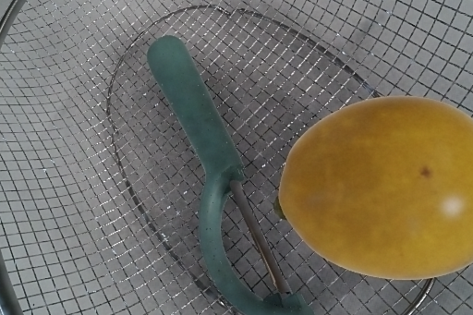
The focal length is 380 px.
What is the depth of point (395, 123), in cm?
10.5
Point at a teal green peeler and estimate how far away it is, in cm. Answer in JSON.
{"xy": [197, 102], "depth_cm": 18.6}
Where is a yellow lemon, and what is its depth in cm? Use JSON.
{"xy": [408, 222], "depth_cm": 9.7}
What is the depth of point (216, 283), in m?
0.155
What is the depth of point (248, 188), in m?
0.192
